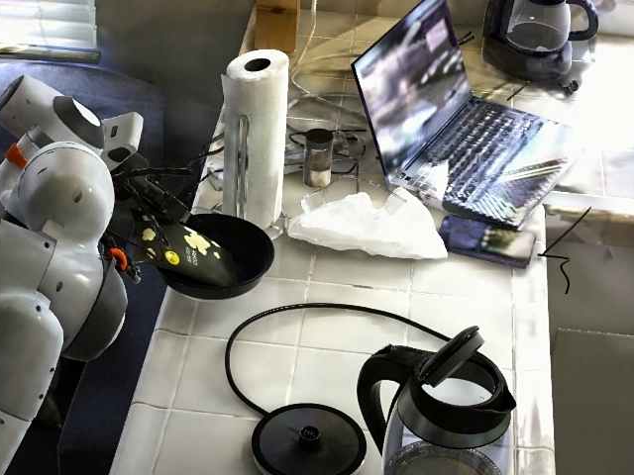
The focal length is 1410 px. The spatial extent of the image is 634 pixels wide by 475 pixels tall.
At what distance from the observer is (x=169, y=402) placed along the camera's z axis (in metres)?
1.91

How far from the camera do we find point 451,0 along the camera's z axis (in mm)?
2792

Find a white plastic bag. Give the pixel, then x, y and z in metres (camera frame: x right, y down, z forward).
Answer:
(375, 231), at (0.091, -0.010, 2.166)

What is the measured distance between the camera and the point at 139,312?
2.55 metres

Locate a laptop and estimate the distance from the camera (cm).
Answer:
(428, 125), 242.4 cm

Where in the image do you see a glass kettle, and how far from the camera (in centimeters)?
(454,432), 162.1 centimeters

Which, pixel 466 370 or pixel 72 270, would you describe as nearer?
pixel 72 270

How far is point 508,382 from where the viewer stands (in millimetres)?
1972

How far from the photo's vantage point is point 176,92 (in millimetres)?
3001

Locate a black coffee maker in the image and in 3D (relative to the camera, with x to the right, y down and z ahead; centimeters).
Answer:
[510, 63], at (36.3, -32.6, 264.7)

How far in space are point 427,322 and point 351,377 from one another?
0.560 ft

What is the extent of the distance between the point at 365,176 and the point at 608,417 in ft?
2.18

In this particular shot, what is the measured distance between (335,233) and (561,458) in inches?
31.36

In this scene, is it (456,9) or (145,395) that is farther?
(456,9)

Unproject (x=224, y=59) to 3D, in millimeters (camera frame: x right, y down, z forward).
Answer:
(-194, -372, 2940)

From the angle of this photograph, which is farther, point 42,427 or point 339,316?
point 42,427

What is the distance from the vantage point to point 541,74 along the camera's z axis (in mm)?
2635

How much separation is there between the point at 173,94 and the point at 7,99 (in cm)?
112.0

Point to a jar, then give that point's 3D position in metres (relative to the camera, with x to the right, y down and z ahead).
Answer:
[316,152], at (-0.001, -0.138, 2.287)

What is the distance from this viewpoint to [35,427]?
100.52 inches

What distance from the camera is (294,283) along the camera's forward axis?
2.13 metres

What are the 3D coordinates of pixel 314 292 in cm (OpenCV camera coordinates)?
(-0.4, 8.2, 211.2)
